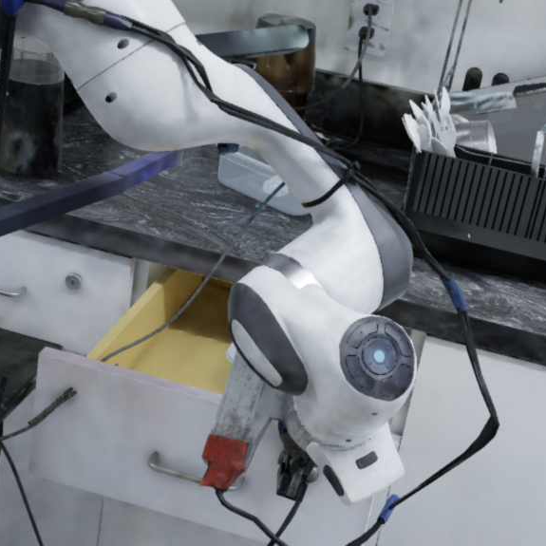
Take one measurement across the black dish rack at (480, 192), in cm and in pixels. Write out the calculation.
Physical span ≈ 15.8 cm
Edges: (502, 271), (522, 159)
Span in pixels = sqrt((522 - 502)^2 + (271 - 159)^2) = 114 px
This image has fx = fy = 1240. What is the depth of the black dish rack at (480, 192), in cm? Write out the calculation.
Depth = focal length * physical span / span in pixels = 1240 * 15.8 / 114 = 171.9 cm
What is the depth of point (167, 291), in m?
1.695
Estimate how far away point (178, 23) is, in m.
1.044
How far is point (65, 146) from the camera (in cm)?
187.1
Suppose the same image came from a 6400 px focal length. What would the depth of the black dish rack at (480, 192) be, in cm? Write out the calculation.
Depth = focal length * physical span / span in pixels = 6400 * 15.8 / 114 = 887.0 cm
